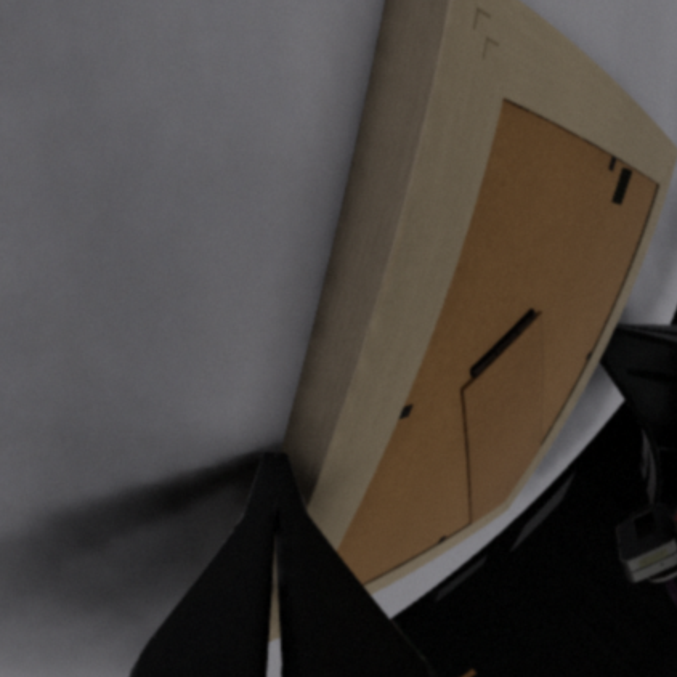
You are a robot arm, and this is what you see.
Find the depth of pixel column 159, row 453. Measure in centimeters. Number only.
10.4
What depth does the camera see pixel column 645, row 247 at, in centimeters? Number only.
19.9
How far away does pixel column 174, row 23 sit from the point where this was shot, in centimeters? Number only.
5.7
